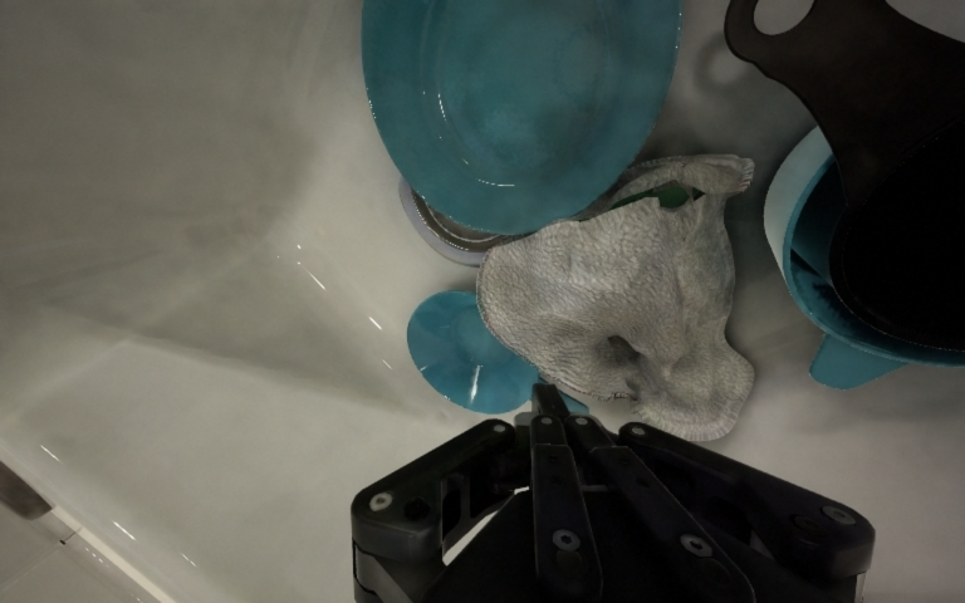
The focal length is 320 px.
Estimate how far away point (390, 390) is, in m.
0.279
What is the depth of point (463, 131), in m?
0.188
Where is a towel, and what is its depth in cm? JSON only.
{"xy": [648, 273], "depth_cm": 14.5}
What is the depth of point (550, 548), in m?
0.062
